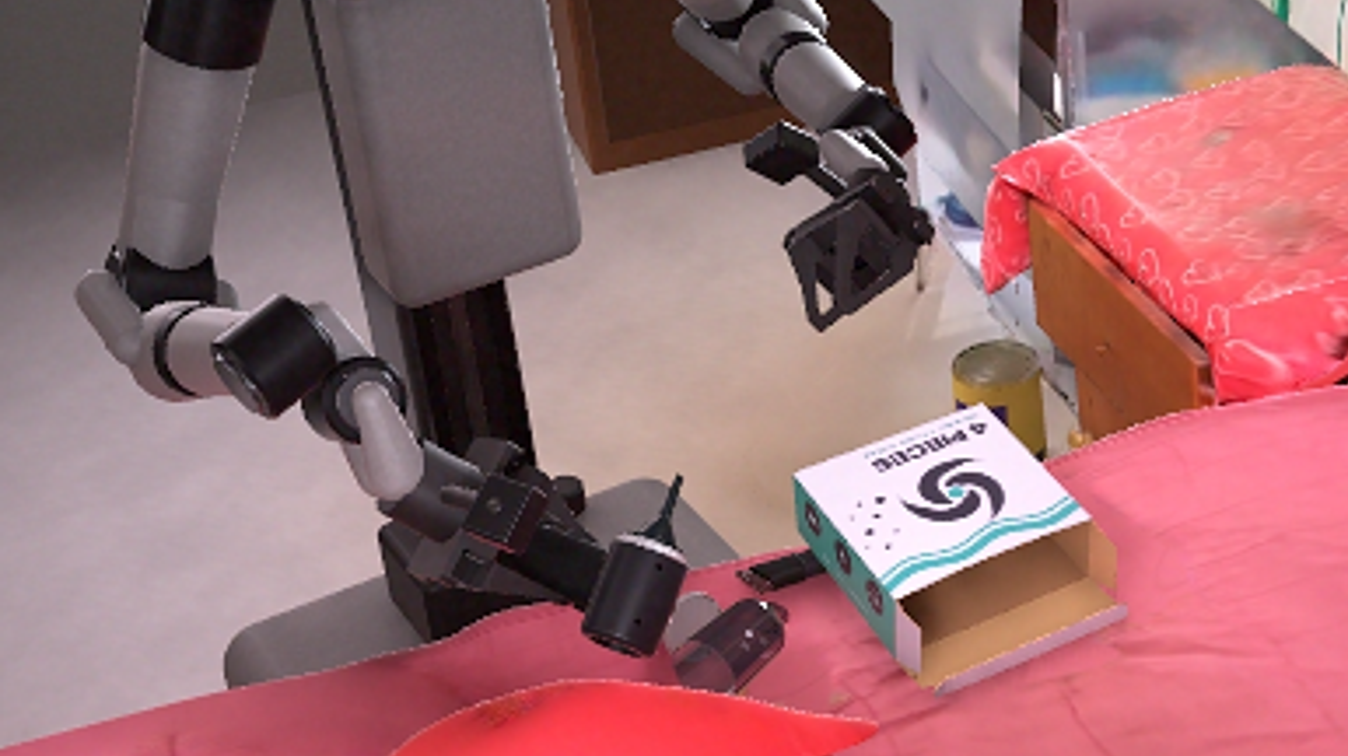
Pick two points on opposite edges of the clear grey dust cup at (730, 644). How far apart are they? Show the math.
True size ≈ 4.9 cm
Endpoints: (709, 623), (759, 673)
Size in pixels = √((759 − 709)² + (673 − 623)²) = 71 px
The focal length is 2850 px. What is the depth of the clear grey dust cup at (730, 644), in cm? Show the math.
Distance = focal length × true size / size in pixels = 2850 × 4.9 / 71 = 196.7 cm
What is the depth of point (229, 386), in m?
1.839
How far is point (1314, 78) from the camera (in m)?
2.544
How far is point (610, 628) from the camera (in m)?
1.873
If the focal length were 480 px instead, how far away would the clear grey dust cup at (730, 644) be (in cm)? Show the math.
Distance = focal length × true size / size in pixels = 480 × 4.9 / 71 = 33.1 cm
